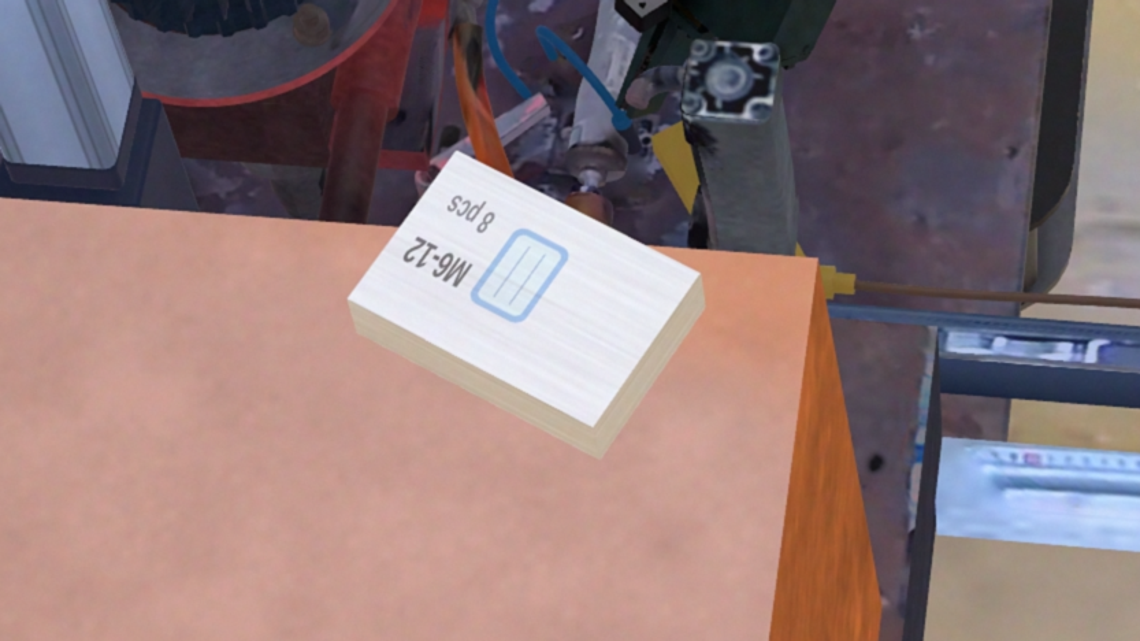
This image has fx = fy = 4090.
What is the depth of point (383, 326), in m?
1.769
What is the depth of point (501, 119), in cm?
238.1
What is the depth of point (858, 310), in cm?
230.2
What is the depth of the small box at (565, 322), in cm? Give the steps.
True size ≈ 13.2 cm
Endpoints: (395, 233), (660, 372)
Apparent size = √((660 - 395)² + (372 - 233)²) = 299 px
Depth = focal length × true size / apparent size = 4090 × 13.2 / 299 = 180.6 cm
